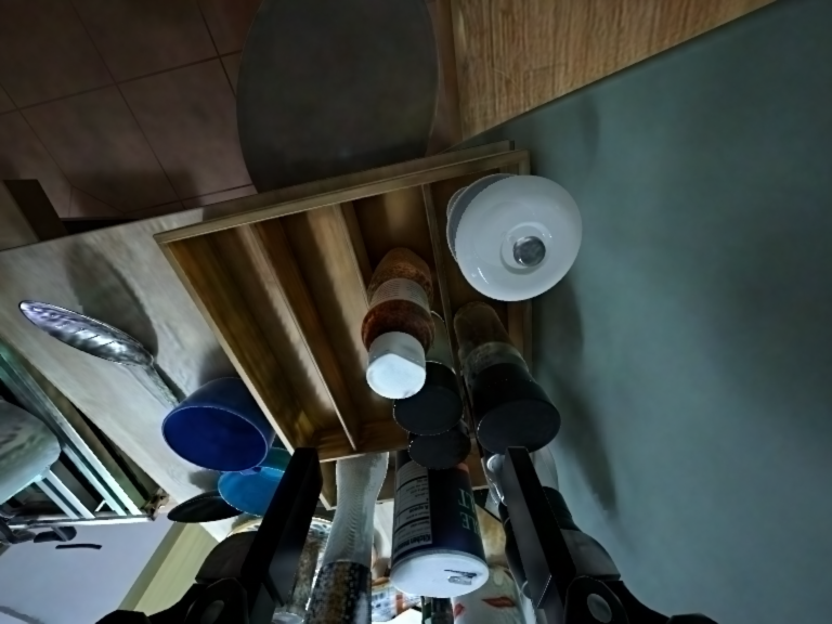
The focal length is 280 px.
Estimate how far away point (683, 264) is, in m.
0.098
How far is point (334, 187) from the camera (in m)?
0.231
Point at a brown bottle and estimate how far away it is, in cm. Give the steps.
Pixel: (397, 276)
Endpoints: (367, 299), (432, 303)
Span in the image = √((432 - 367)² + (303 - 299)²) = 65 px
Real span ≈ 4.7 cm
Depth = focal length × real span / span in the image = 280 × 4.7 / 65 = 20.2 cm
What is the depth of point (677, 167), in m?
0.094
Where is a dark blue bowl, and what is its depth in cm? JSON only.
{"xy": [216, 431], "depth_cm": 34.6}
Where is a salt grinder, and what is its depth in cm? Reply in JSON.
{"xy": [359, 530], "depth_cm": 26.8}
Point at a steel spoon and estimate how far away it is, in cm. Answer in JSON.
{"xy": [137, 351], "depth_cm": 30.0}
